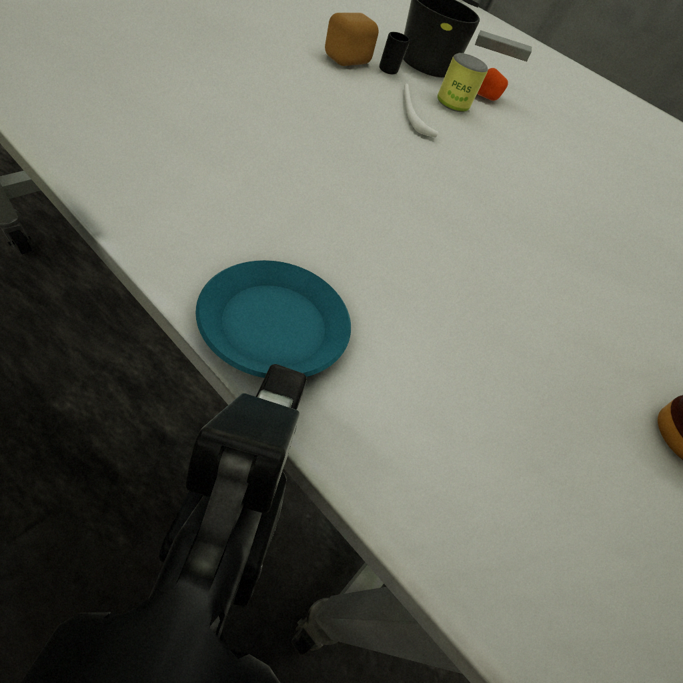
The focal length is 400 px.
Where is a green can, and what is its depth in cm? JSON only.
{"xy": [459, 91], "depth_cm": 49.6}
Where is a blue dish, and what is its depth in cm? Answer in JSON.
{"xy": [238, 328], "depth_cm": 24.5}
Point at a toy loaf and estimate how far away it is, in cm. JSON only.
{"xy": [354, 33], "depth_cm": 48.1}
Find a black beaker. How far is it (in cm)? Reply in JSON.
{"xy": [393, 65], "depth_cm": 52.5}
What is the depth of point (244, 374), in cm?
23.7
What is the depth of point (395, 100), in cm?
49.5
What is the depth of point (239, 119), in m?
0.390
